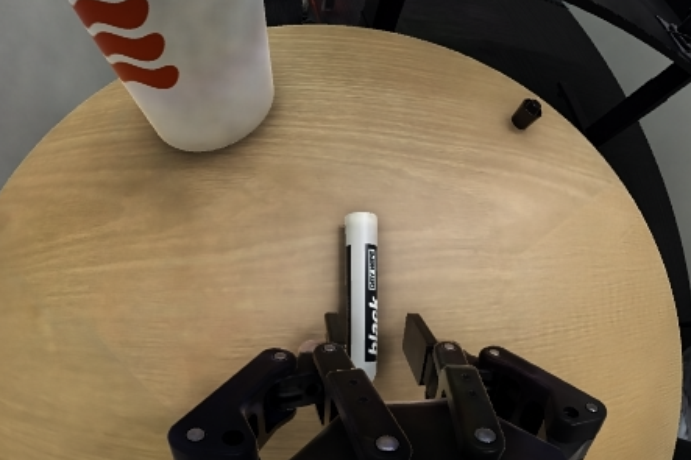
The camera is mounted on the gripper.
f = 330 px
[request] On the wrist camera, does the arm need to shift up or down to be pointed dead at the black marker cap?
[reply] Up.
[request] On the wrist camera, does the arm need to shift up or down to be pointed dead at the white marker at pixel (365,293)?
[reply] Up.
[request] On the wrist camera, does the arm need to shift up or down to be pointed dead at the spot at pixel (529,279)?
[reply] Up.
[request] On the wrist camera, does the arm need to shift up or down to be pointed dead at the spot at pixel (609,286)?
[reply] Up.
[request] What's the lateral misalignment of the black marker cap relative to the jaws?
[reply] 13.3 cm right.
[request] Camera distance of the black marker cap?
[reply] Roughly 20.8 cm.
